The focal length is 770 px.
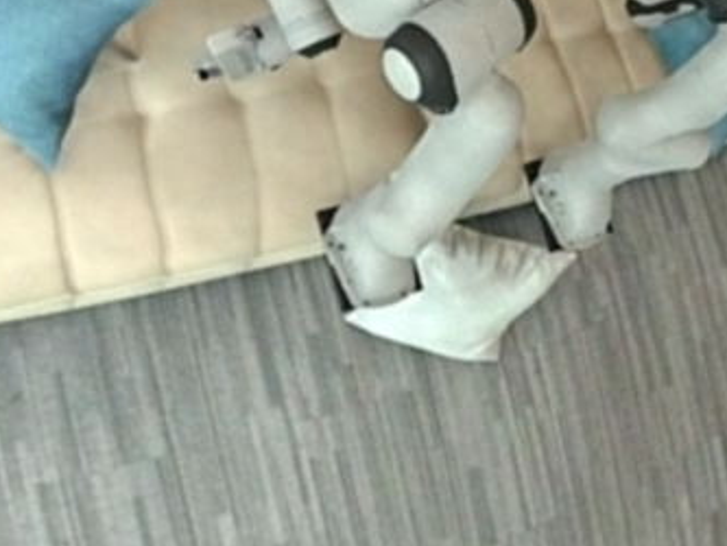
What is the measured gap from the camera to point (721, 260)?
2.392 metres

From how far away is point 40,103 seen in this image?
4.014 ft

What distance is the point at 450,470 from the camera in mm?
1974

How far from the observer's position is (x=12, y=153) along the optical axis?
4.458 feet

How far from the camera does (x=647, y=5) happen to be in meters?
1.442

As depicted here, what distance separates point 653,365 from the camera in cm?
223.4

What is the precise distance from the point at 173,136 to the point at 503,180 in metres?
0.752

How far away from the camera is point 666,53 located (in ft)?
6.194

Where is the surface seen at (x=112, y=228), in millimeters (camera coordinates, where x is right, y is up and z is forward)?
(-477, 82, 1404)

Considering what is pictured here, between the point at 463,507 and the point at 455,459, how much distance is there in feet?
0.436

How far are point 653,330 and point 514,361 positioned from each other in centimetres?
51.1

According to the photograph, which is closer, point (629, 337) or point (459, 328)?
point (459, 328)

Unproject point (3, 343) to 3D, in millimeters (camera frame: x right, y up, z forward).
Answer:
(-834, -185, 1659)

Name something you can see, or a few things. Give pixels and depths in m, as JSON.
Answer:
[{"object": "blue cushion", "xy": [55, 16], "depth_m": 1.135}]

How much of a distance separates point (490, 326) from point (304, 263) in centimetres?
48.9

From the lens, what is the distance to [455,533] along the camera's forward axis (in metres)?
1.953
